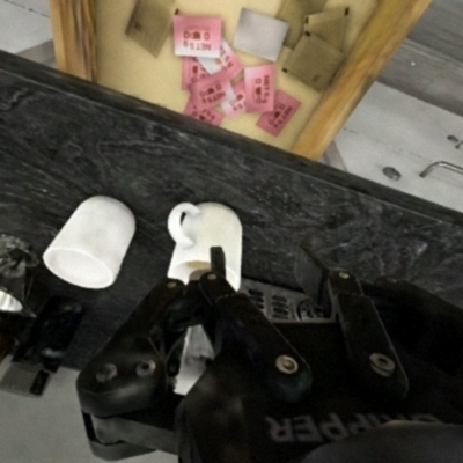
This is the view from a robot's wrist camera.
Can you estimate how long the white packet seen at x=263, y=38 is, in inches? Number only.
2.2
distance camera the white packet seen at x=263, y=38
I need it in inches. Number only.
12.0
